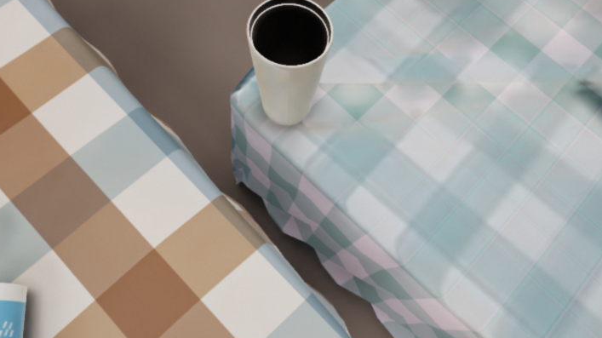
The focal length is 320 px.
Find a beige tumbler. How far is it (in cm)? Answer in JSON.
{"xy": [301, 51], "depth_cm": 36.2}
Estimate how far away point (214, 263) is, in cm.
28.7
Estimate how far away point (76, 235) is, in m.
0.29
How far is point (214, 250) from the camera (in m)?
0.29
